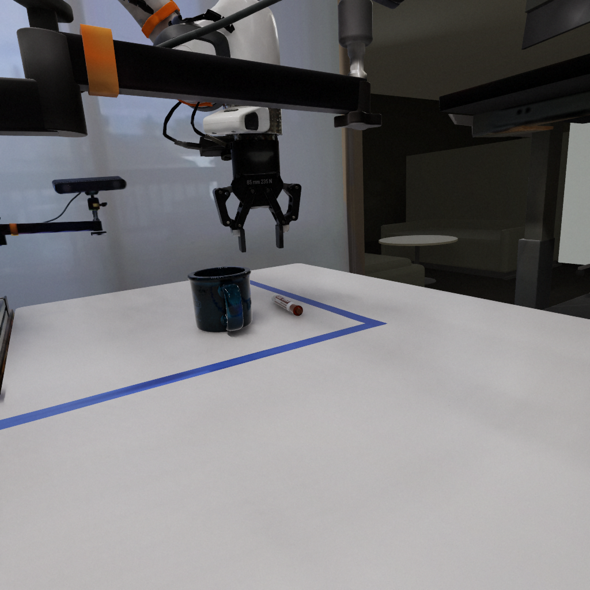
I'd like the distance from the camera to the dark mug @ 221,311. 645 millimeters.
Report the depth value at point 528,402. 394 millimeters.
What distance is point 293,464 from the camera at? 324 millimeters.
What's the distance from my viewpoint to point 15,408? 445 millimeters.
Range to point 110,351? 601 millimeters.
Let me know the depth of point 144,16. 633 millimeters.
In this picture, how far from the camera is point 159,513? 281 millimeters.
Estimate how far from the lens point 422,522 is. 260 millimeters.
